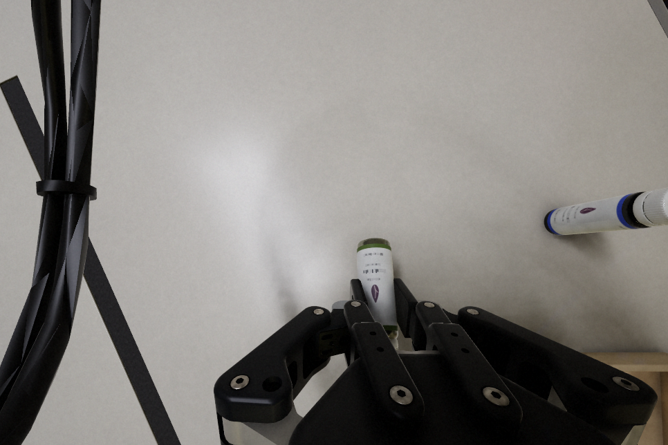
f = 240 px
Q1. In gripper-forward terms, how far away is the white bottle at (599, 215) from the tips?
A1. about 19 mm

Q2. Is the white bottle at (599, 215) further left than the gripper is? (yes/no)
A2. no

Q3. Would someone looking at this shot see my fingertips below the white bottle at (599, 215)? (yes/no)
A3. yes

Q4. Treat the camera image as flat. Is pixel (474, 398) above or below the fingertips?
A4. below

